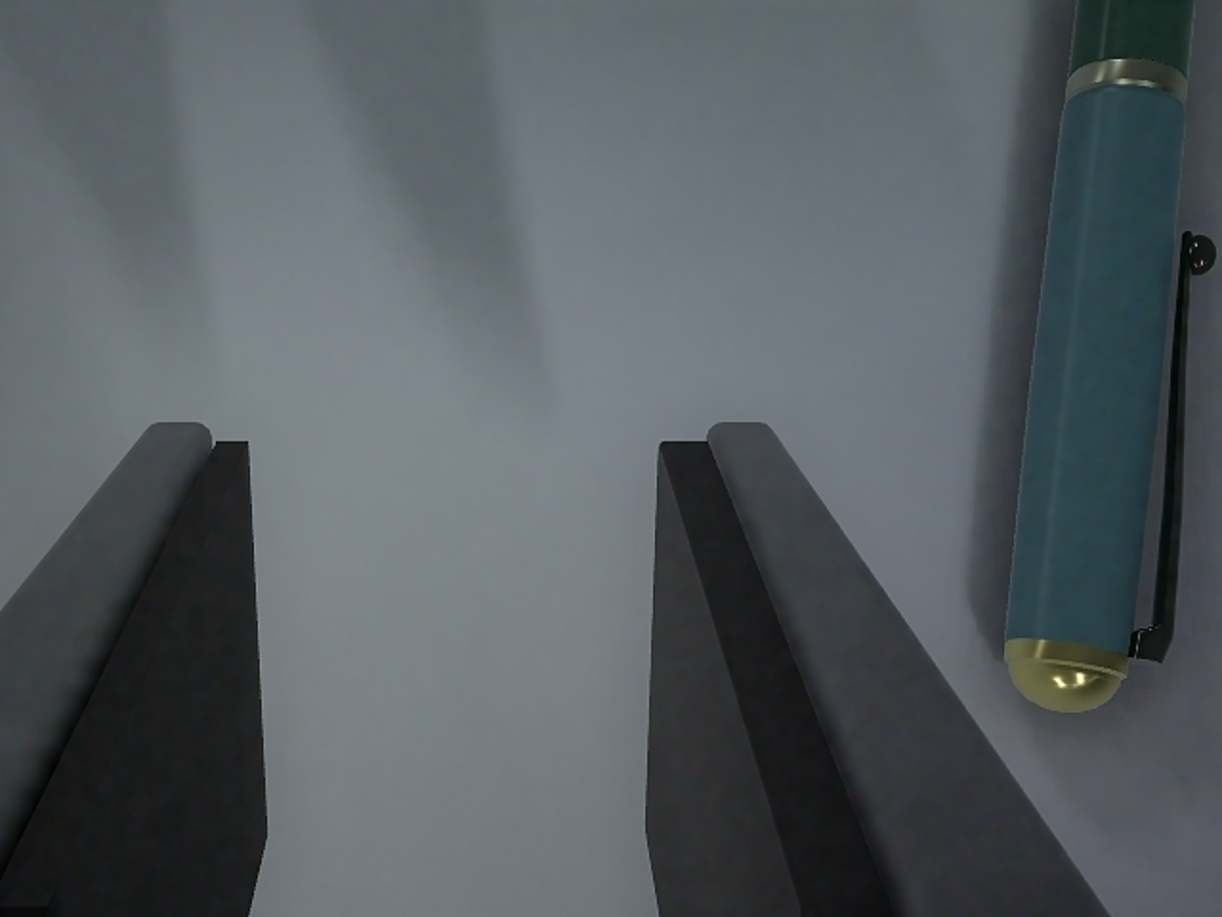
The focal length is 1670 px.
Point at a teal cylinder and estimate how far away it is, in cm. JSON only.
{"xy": [1110, 123], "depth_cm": 15.9}
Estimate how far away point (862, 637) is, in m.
0.074
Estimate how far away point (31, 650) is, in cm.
7.3
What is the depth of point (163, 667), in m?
0.076
